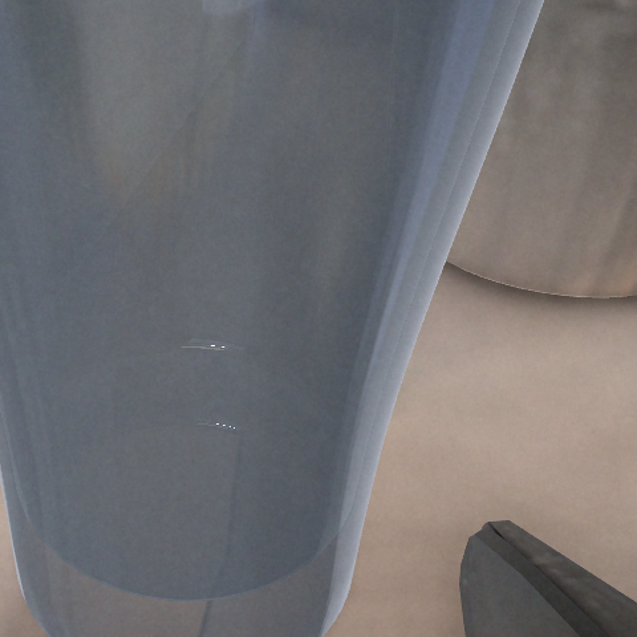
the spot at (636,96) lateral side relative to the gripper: Right.
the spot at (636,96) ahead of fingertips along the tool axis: 8 centimetres.
